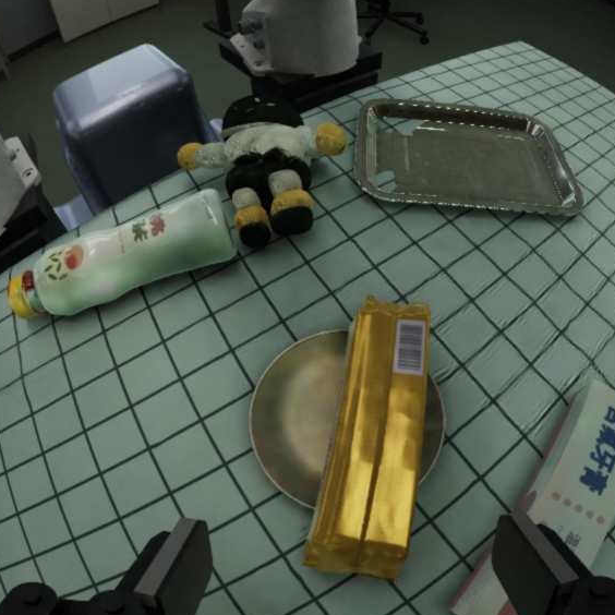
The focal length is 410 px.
Q1. Fingertips to the toothpaste box located at (601, 418): how far, in cm? Roughly is fine.
A1. ~21 cm

Q2. How far forward along the approach axis does the bottle located at (122, 264) sit relative to the gripper's fingertips, in cm? Roughly is fine.
A2. ~19 cm

Q3. Sideways move to line up with the biscuit packet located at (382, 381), please. Measure in cm. Roughly is fine.
A3. right 2 cm

Q4. The bottle located at (122, 264) is the target. How far do I shift sideways and vertically to align, in cm? Roughly is fine.
A4. left 17 cm, up 9 cm

Q5. What move in the plane at right angles to the fingers makes the tool tip face the plush toy head-on, in cm? Roughly is fine.
A5. left 6 cm, up 20 cm

Q6. How far left or right, up or down, and forward or back must the fingertips move to reach the tray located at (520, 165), in cm? Roughly is fine.
A6. right 21 cm, up 20 cm, forward 32 cm

Q7. Sighting down the gripper, is the spot at (431, 442) within 5 cm of that line?
A7. no

Q8. Is the spot at (335, 158) less than 73 cm away from the gripper tips or not?
A8. yes

